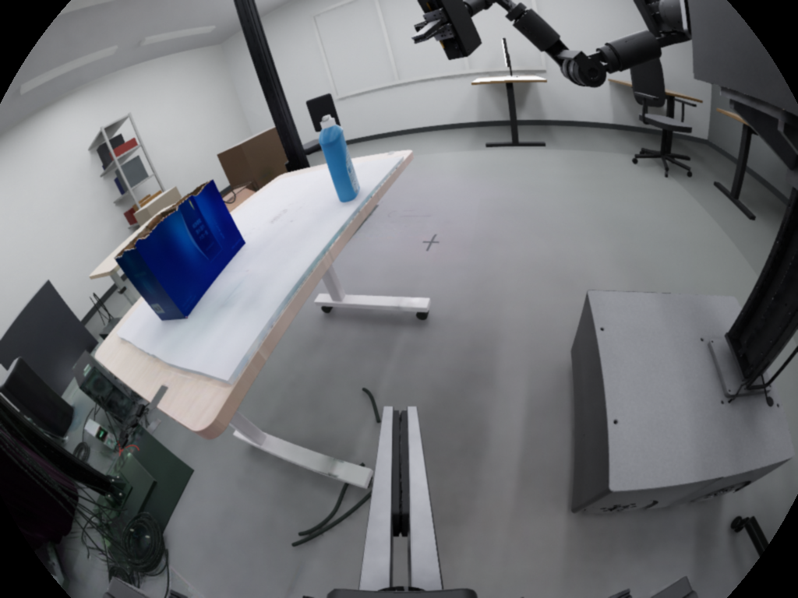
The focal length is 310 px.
How big is the sideways gap from the hand to pixel (x=274, y=336), and which way? Give it in centimeters. Use signs: + is right.
=> -17.5
How far forward until the jaws are level with pixel (x=247, y=350)? Give it in centimeters.
=> 21.0
How far away is pixel (x=182, y=412) from the hand's fingertips? Give it in centimeters.
=> 35.9
Which side would I find pixel (x=247, y=350) on relative to my fingers, left or right?
=> left
